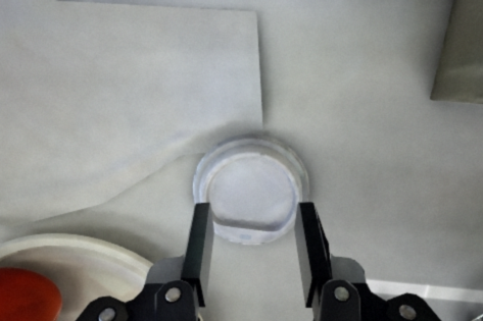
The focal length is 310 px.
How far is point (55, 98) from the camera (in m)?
0.228
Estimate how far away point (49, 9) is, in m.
0.210
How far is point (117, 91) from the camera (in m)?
0.225
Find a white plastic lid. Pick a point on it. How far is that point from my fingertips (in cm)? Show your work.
Where the fingertips would meet: pixel (256, 215), depth ≈ 13.9 cm
White plastic lid: pixel (260, 208), depth ≈ 23.8 cm
Forward = object depth - fingertip depth = 23.8 - 13.9 = 9.9 cm
Right of the fingertips ≈ 0.5 cm
Down from the fingertips ≈ 0.5 cm
Straight-line distance = √(forward² + right² + down²) = √(9.9² + 0.5² + 0.5²) = 9.9 cm
